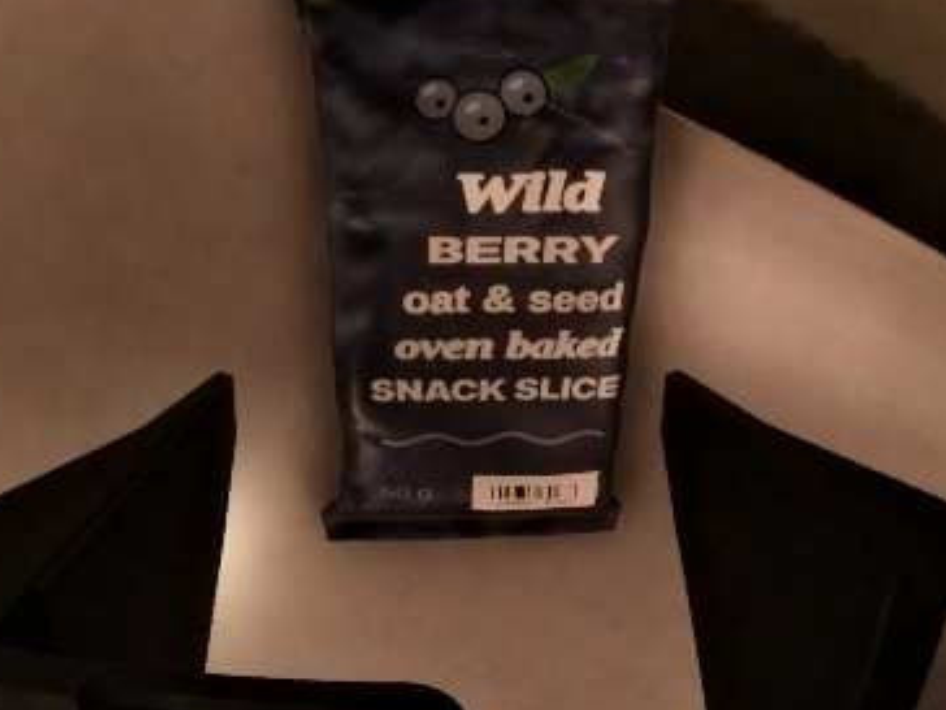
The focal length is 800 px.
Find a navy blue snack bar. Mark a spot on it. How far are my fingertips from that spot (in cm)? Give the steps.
Where the fingertips would meet: pixel (450, 409), depth ≈ 13.4 cm
Navy blue snack bar: pixel (458, 81), depth ≈ 13.2 cm
Forward = object depth − fingertip depth = 13.2 − 13.4 = -0.2 cm
Right of the fingertips ≈ 0.1 cm
Down from the fingertips ≈ -5.5 cm
Total distance = √(forward² + right² + down²) = √((-0.2)² + 0.1² + (-5.5)²) = 5.5 cm
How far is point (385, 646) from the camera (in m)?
0.201
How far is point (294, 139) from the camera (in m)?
0.152
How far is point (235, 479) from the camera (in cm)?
18.1
